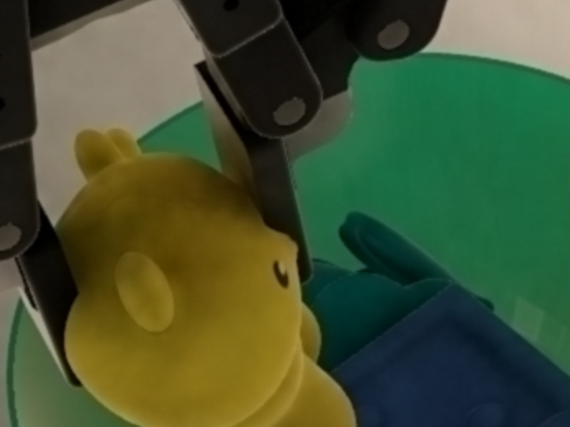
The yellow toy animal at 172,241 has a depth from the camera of 36cm.
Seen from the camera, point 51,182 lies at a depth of 61cm.
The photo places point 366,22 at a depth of 35cm.
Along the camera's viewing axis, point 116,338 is 36cm out.
